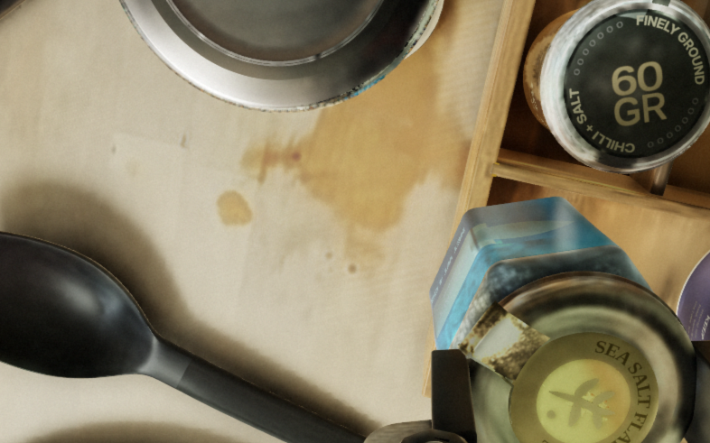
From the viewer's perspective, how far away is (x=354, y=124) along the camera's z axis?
0.345m

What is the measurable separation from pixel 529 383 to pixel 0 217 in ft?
0.978

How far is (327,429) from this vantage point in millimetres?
370

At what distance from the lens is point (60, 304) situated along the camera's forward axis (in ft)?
1.238

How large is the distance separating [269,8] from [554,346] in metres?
0.084

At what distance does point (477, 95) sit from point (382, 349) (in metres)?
0.126

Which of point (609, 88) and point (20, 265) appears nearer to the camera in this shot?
point (609, 88)

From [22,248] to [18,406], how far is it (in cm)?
9.1

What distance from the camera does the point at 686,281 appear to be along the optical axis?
1.096ft

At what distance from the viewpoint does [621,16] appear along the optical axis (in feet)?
0.765

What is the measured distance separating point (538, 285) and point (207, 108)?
0.763ft

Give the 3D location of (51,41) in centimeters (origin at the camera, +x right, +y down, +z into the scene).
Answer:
(-12.9, -7.6, 35.2)

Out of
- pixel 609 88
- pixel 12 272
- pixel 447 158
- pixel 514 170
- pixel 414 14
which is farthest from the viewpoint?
pixel 12 272

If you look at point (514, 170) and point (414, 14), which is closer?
point (414, 14)

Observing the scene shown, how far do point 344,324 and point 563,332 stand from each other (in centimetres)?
22.5

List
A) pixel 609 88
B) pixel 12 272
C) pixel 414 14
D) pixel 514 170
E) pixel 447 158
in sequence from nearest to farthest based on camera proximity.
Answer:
pixel 414 14 → pixel 609 88 → pixel 514 170 → pixel 447 158 → pixel 12 272

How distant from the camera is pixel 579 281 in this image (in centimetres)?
14.7

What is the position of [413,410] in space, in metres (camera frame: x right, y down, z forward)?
(0.028, 0.092, 0.375)

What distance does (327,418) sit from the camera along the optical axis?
1.250ft

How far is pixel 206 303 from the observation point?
373mm

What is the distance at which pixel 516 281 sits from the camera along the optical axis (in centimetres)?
16.3

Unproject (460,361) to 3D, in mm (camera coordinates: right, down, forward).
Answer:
(21, 28, 153)
